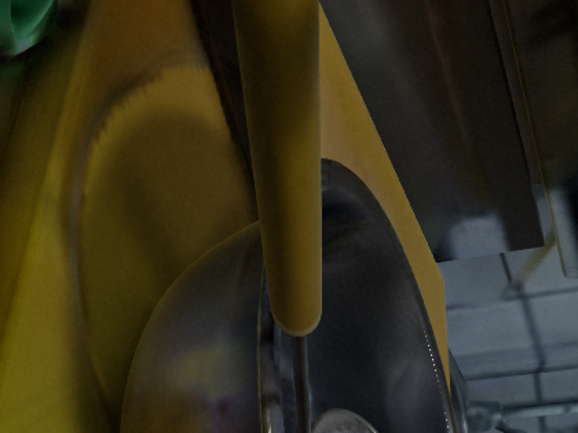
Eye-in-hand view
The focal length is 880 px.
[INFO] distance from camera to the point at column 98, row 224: 28.2 cm
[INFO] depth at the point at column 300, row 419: 23.9 cm
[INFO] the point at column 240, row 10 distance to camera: 10.8 cm
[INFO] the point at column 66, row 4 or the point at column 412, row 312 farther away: The point at column 412, row 312
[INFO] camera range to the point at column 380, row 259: 36.3 cm
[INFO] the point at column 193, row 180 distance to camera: 35.5 cm
